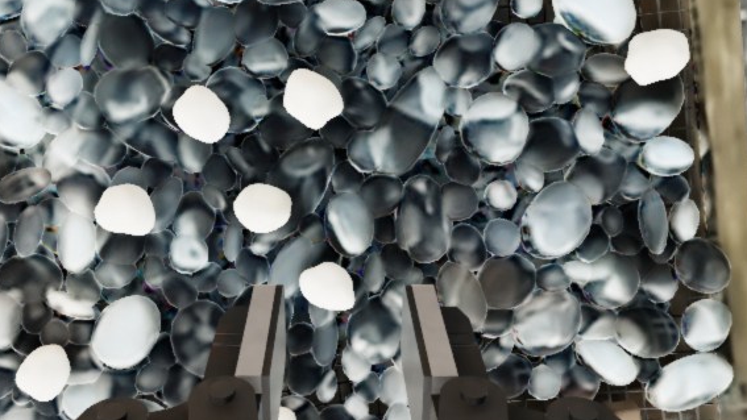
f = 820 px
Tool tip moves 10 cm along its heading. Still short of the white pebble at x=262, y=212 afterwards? yes
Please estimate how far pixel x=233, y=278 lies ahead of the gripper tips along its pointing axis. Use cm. Approximately 15.6 cm.
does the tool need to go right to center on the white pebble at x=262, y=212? no
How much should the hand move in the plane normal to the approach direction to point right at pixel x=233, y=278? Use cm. Left 4.6 cm, then down 7.4 cm.
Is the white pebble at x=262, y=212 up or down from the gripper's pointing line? Down.
